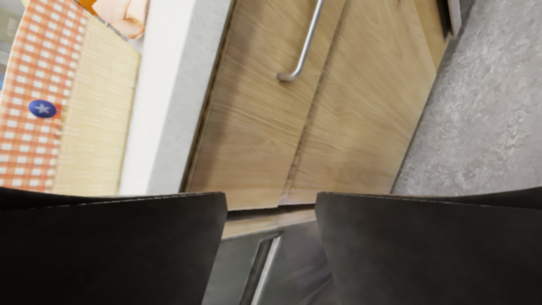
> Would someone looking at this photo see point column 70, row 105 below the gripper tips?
No.
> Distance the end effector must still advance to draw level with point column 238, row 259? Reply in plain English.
0.069 metres or so.
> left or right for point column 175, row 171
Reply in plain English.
Going by the photo, left.
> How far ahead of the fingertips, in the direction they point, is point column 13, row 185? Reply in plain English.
0.075 metres from the fingertips.
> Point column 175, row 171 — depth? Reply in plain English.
It's about 0.186 metres away.
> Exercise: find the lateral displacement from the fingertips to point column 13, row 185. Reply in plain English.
About 0.236 metres left, I think.
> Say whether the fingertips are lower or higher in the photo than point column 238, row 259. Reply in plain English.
The fingertips are higher in the photo.
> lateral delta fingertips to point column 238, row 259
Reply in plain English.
About 0.039 metres left, I think.
